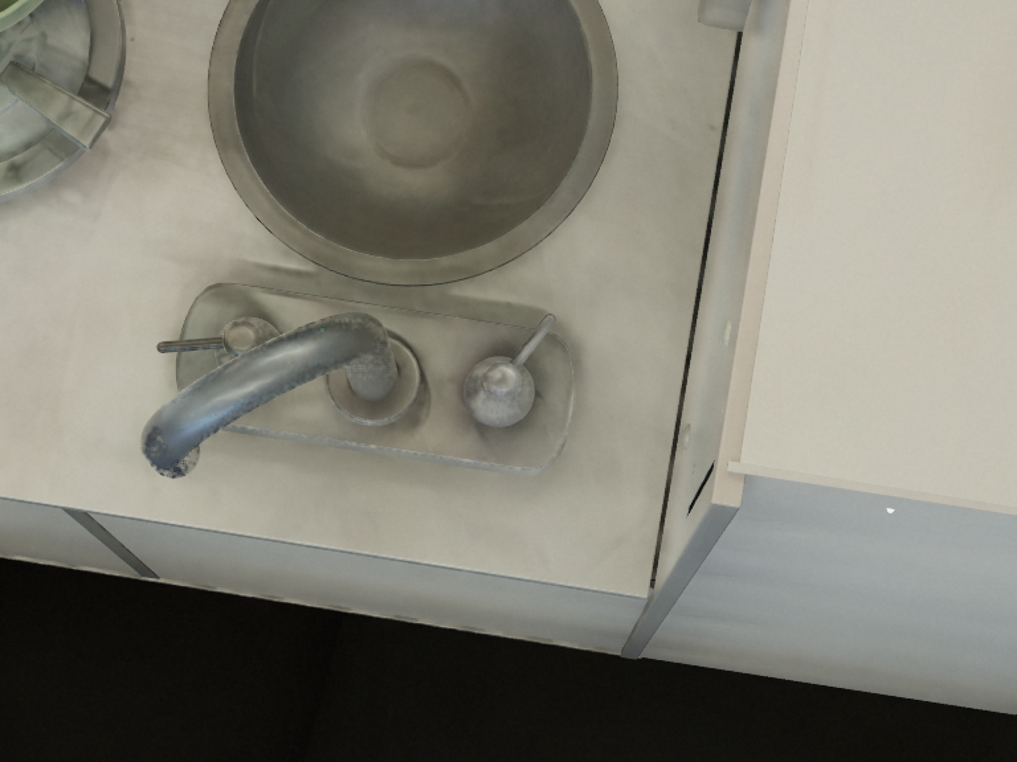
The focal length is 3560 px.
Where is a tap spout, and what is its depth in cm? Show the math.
Position in the image: (260, 380)
Opposite edges: (140, 441), (390, 343)
Span in pixels = sqrt((390 - 140)^2 + (441 - 343)^2) = 269 px
Physical span: about 9.7 cm
Depth = focal length * physical span / span in pixels = 3560 * 9.7 / 269 = 128.4 cm
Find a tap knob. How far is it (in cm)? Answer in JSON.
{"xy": [491, 385], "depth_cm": 135.3}
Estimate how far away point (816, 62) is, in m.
1.048
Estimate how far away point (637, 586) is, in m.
1.409
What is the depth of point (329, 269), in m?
1.425
